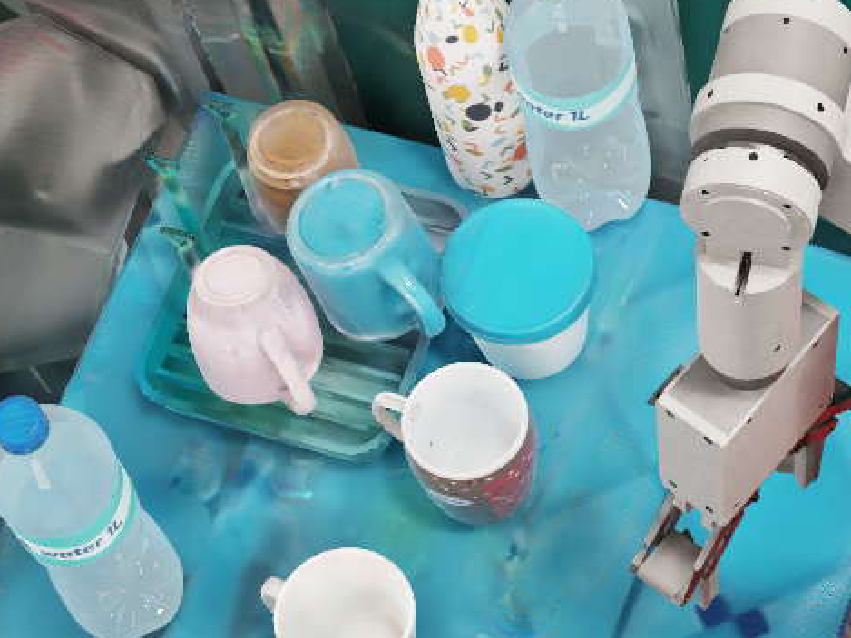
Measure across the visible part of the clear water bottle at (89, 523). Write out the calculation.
Actual size ≈ 7.2 cm
Edge pixels: (36, 558), (135, 493)
Size in the image = √((135 - 36)² + (558 - 493)²) = 118 px
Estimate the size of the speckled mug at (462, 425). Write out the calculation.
Actual size ≈ 10.9 cm
Edge pixels: (428, 375), (519, 509)
Size in the image = √((519 - 428)² + (509 - 375)²) = 162 px
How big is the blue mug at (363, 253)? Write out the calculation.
Actual size ≈ 11.6 cm
Edge pixels: (321, 177), (408, 331)
Size in the image = √((408 - 321)² + (331 - 177)²) = 177 px
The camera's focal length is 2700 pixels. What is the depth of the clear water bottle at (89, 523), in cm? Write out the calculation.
Distance from the camera = focal length × actual size / size in the image = 2700 × 7.2 / 118 = 164.7 cm
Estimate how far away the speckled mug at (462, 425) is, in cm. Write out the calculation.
Distance from the camera = focal length × actual size / size in the image = 2700 × 10.9 / 162 = 181.7 cm
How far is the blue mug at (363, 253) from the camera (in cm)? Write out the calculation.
Distance from the camera = focal length × actual size / size in the image = 2700 × 11.6 / 177 = 176.9 cm
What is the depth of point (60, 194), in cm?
222.7
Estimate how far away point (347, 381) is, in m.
1.834
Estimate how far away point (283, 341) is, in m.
1.708
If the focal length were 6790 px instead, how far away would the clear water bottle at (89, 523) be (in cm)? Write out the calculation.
Distance from the camera = focal length × actual size / size in the image = 6790 × 7.2 / 118 = 414.3 cm
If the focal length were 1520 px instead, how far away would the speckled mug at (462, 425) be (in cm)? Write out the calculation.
Distance from the camera = focal length × actual size / size in the image = 1520 × 10.9 / 162 = 102.3 cm
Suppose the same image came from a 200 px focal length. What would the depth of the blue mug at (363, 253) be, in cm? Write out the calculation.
Distance from the camera = focal length × actual size / size in the image = 200 × 11.6 / 177 = 13.1 cm
